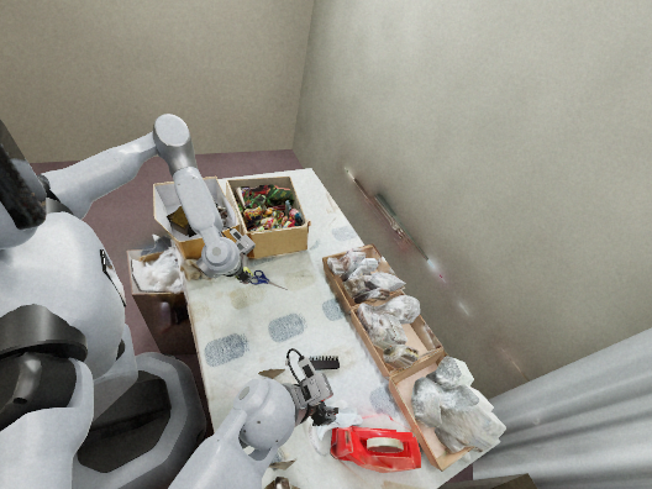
Query: Next: the brown tray near [416, 371] or the red tape dispenser near [345, 448], which is closer to the camera?
[A] the red tape dispenser
[B] the brown tray
Result: A
Query: For this image, determine the depth of the point at [224, 206].
[A] 1257 mm
[B] 2322 mm
Result: A
Query: how far away is the point at [420, 320] from the camera in this shot
[A] 1098 mm
[B] 1718 mm
Result: A
Query: For the log: distance between the red tape dispenser near [345, 448] and the brown tray near [416, 371]?
[A] 96 mm
[B] 367 mm
[C] 150 mm
[D] 234 mm
Result: B
Query: Can you tell how much farther the camera is from the point at [156, 406] than from the point at [19, 220]?
[A] 716 mm
[B] 1558 mm
[C] 329 mm
[D] 3390 mm
Result: A
